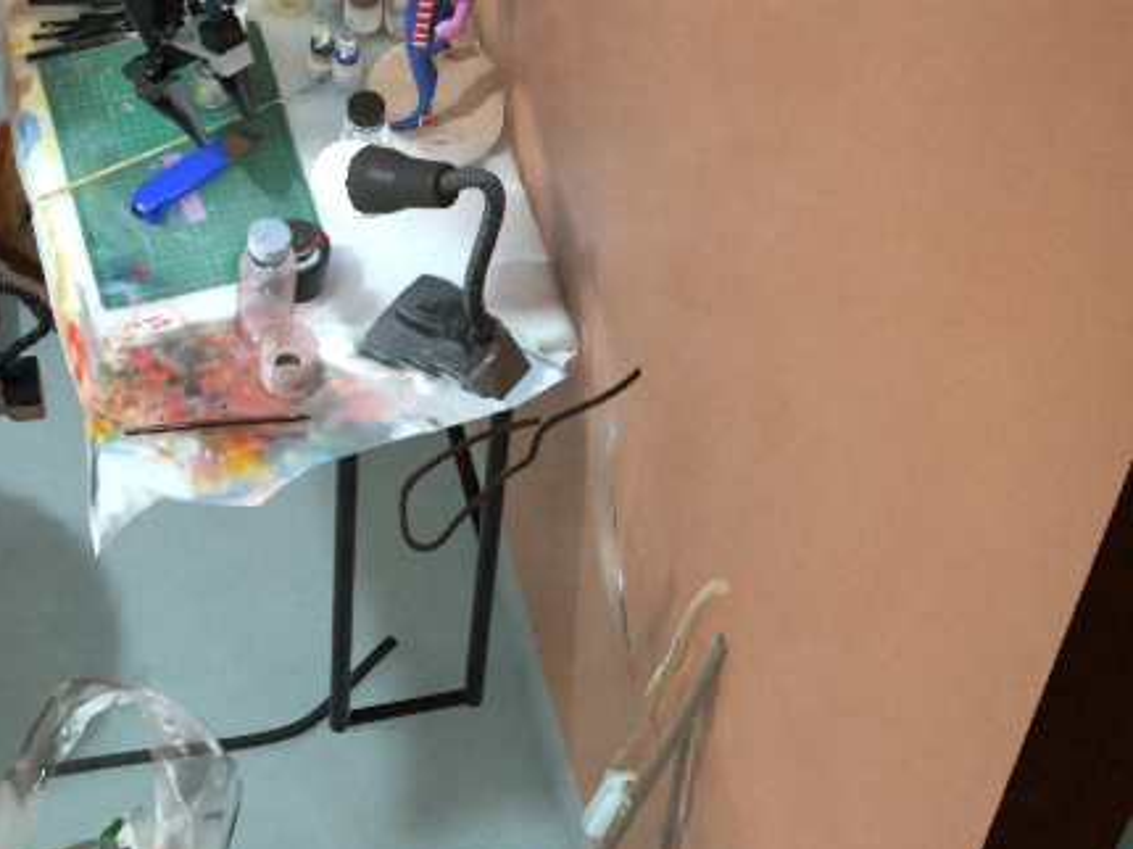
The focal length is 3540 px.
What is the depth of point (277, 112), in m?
3.396
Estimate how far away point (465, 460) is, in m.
3.658
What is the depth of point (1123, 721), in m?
2.243
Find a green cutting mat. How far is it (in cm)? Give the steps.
Location: (191, 251)
Edges: (90, 260), (305, 174)
Size in pixels = sqrt((305 - 90)^2 + (260 - 174)^2) = 232 px
True size ≈ 22.4 cm
Distance from the camera = focal length * true size / size in pixels = 3540 * 22.4 / 232 = 341.8 cm
